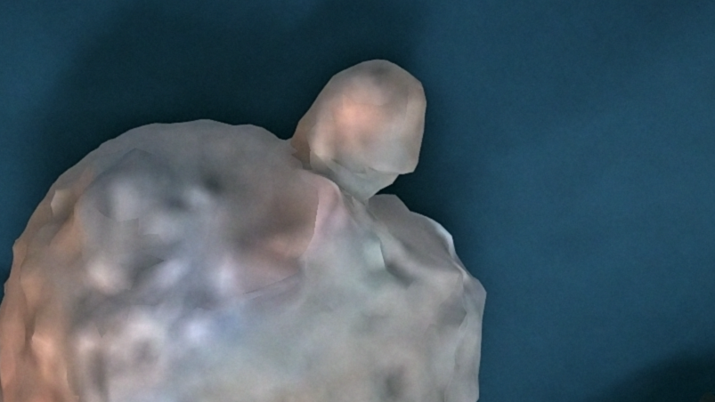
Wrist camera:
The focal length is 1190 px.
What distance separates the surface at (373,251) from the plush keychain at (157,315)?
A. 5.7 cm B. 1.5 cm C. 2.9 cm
C. 2.9 cm
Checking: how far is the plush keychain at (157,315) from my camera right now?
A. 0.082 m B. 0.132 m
B. 0.132 m
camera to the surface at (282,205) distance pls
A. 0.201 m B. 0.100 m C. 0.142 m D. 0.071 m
C. 0.142 m
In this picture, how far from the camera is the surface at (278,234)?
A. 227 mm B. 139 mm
B. 139 mm
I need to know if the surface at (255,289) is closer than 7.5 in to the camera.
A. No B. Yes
B. Yes
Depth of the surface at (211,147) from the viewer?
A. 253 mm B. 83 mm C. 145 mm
C. 145 mm
